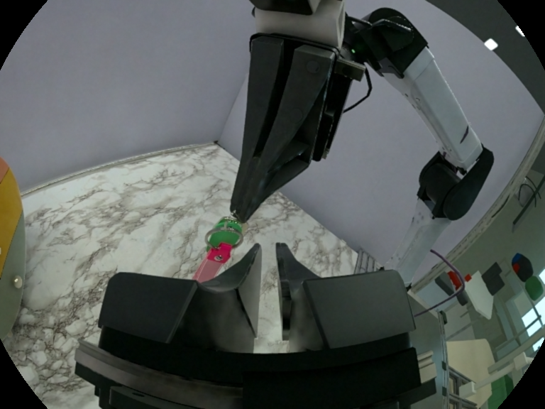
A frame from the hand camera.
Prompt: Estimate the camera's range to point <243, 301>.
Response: Around 2.8 inches.

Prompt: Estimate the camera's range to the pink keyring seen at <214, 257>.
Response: Around 6.5 inches.

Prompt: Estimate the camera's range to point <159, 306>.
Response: Around 1.2 inches.

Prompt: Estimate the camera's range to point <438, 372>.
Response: Around 15.0 inches.

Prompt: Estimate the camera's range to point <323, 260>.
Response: Around 23.1 inches.

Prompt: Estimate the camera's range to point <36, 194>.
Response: Around 10.2 inches.

